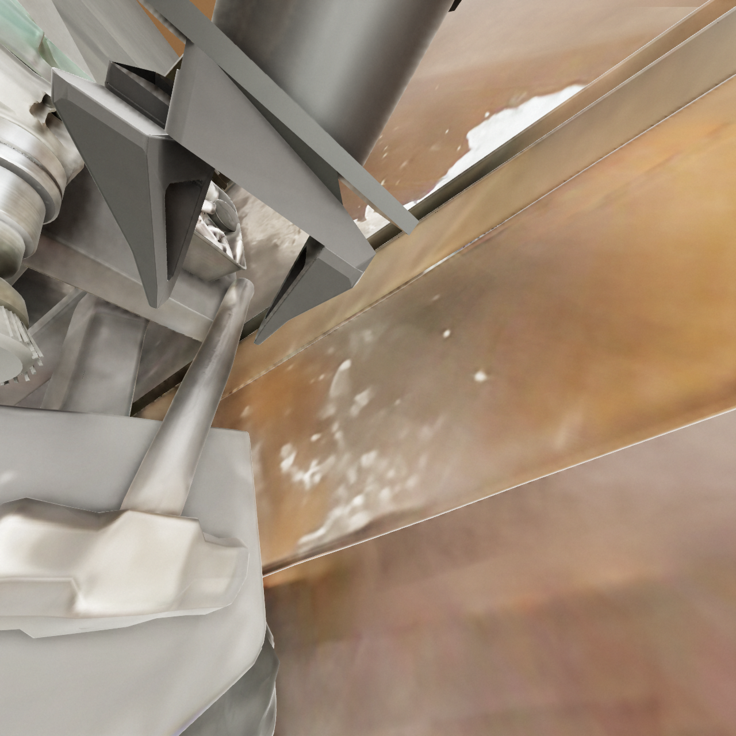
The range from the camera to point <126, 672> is 118 mm.
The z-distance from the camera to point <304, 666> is 287 mm.
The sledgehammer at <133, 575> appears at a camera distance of 110 mm.
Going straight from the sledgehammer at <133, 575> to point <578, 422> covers 269 mm.
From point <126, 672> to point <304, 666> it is 270 mm.
